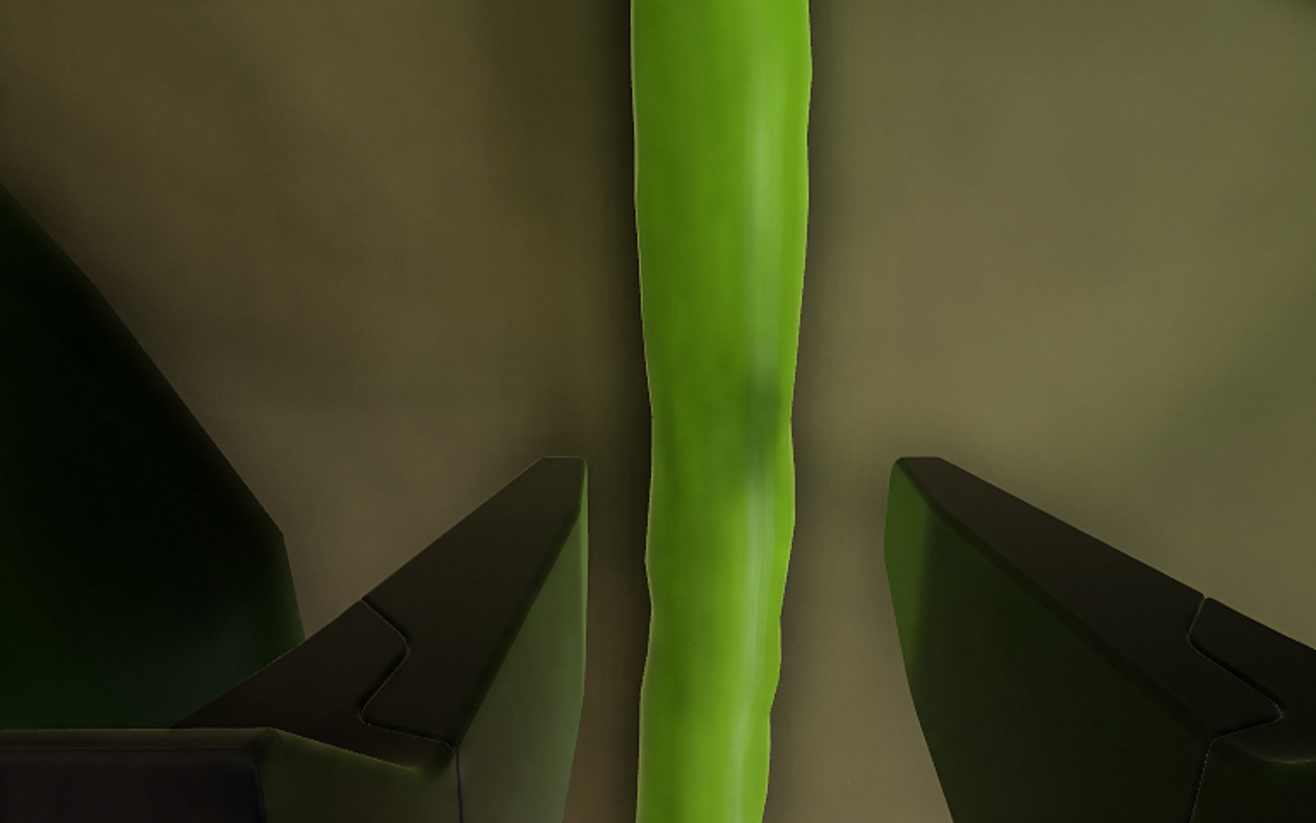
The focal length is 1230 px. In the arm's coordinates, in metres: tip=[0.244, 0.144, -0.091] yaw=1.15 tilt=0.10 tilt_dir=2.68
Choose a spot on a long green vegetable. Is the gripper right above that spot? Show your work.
Long green vegetable: pixel (708, 228)
Spot straight below the gripper: (732, 491)
Error right in the picture: about -0.003 m
Error up in the picture: about 0.025 m
Picture right, in the arm's axes = (cos(yaw), sin(yaw)) = (cos(1.15), sin(1.15)) = (0.408, 0.913)
Picture up, in the arm's axes = (-sin(yaw), cos(yaw)) = (-0.913, 0.408)
Move = error right * picture right + error up * picture up = -0.003 * (0.408, 0.913) + 0.025 * (-0.913, 0.408) = (-0.024, 0.007) m
Target = tip + move = (0.244, 0.144) + (-0.024, 0.007) = (0.220, 0.151) m
Length of the move = sqrt((-0.024)^2 + 0.007^2) = 0.025 m
Lined up (within 0.02 m)? 0.025 >= 0.02, so no
